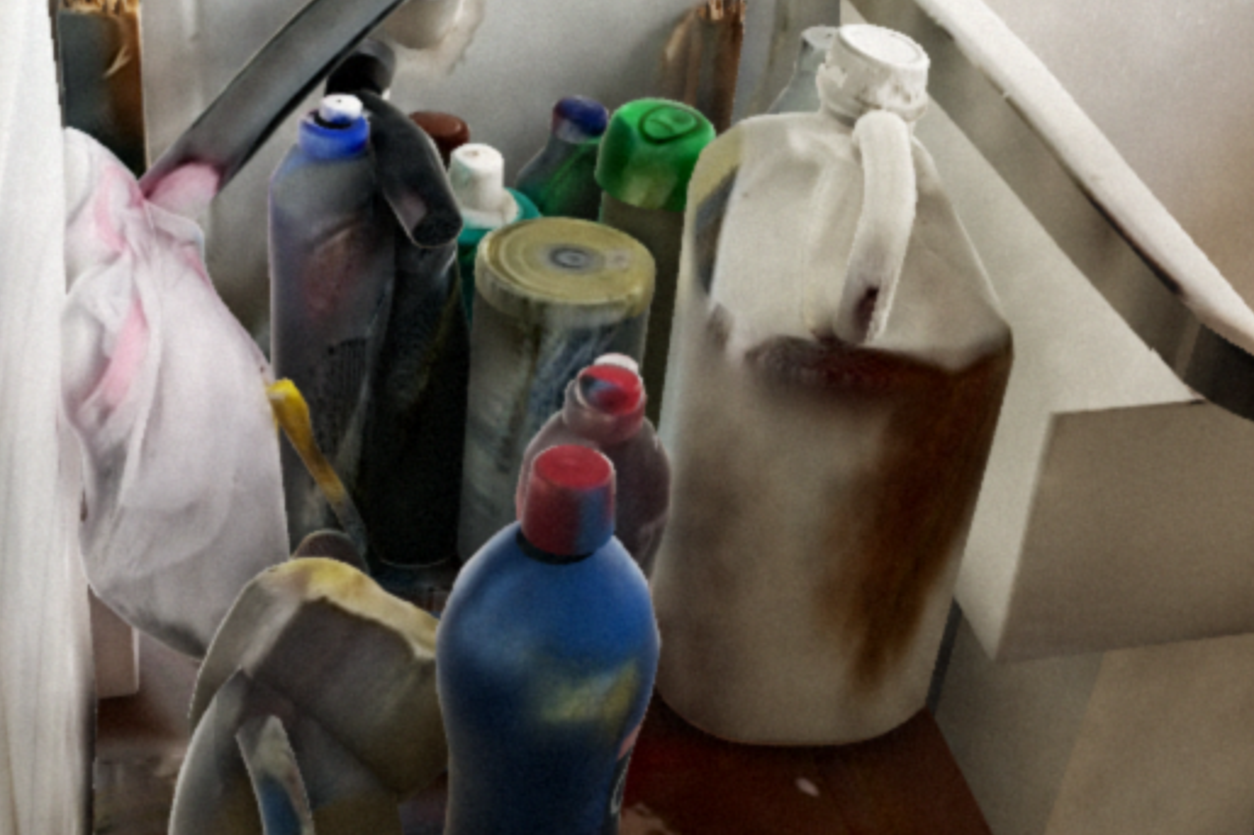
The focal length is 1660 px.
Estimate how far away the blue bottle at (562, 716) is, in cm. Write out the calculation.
Physical size ~ 7.0 cm
Opposite edges: (443, 716), (645, 716)
Size in the image = 645 - 443 = 202 px
Depth = focal length * physical size / size in the image = 1660 * 7.0 / 202 = 57.5 cm
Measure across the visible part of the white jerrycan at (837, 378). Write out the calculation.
Physical size ~ 29.5 cm
Opposite edges: (793, 744), (870, 112)
Size in the image = sqrt((870 - 793)**2 + (744 - 112)**2) = 637 px
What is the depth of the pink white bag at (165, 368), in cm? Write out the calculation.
Physical size ~ 20.7 cm
Opposite edges: (151, 204), (191, 659)
Size in the image = sqrt((191 - 151)**2 + (659 - 204)**2) = 457 px
Depth = focal length * physical size / size in the image = 1660 * 20.7 / 457 = 75.2 cm
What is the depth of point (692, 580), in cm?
74.2
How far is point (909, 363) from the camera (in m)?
0.674
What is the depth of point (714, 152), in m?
0.764
